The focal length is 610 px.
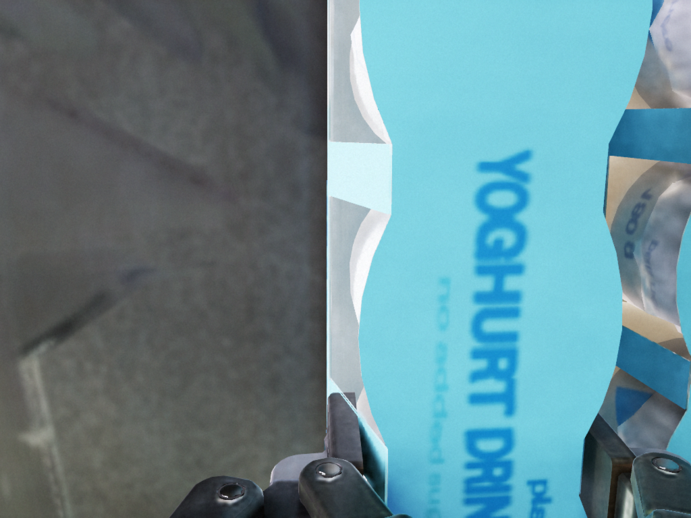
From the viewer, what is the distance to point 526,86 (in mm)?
116

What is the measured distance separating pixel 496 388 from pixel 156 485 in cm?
19.9

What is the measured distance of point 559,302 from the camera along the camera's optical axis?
0.410 ft

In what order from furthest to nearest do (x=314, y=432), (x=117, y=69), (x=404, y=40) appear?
(x=314, y=432) > (x=117, y=69) > (x=404, y=40)

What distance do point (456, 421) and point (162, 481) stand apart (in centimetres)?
18.9

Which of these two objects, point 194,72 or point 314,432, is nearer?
point 194,72

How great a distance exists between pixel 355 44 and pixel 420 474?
0.093 metres

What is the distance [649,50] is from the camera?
0.542ft

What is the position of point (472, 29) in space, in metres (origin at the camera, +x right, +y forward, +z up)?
(0.024, 0.112, 0.043)

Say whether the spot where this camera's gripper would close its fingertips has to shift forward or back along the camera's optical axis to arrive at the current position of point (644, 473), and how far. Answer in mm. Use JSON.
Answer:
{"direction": "back", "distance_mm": 51}

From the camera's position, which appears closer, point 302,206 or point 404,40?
point 404,40

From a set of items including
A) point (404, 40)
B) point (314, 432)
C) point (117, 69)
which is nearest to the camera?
point (404, 40)

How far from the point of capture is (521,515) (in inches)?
5.29

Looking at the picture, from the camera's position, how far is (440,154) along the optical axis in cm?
11.7

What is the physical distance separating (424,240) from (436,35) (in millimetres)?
38

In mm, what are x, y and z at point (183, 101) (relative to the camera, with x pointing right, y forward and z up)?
(-63, 234, 61)

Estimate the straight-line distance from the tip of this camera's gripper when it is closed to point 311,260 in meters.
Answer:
0.103

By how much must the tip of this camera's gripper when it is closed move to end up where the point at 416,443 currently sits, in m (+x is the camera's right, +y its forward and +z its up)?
(-0.013, -0.038, 0.004)

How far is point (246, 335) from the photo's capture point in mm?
256

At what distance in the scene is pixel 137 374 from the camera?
25.9 centimetres

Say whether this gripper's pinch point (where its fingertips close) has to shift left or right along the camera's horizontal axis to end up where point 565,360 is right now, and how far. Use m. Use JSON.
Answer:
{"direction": "right", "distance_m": 0.018}

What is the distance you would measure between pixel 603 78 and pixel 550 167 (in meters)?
0.019

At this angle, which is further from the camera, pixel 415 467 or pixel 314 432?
pixel 314 432

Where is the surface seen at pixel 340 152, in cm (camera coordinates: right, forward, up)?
(-0.1, 14.5, 2.6)

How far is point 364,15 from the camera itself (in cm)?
11.0

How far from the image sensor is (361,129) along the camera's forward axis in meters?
0.208

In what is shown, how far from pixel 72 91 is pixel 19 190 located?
0.045 metres
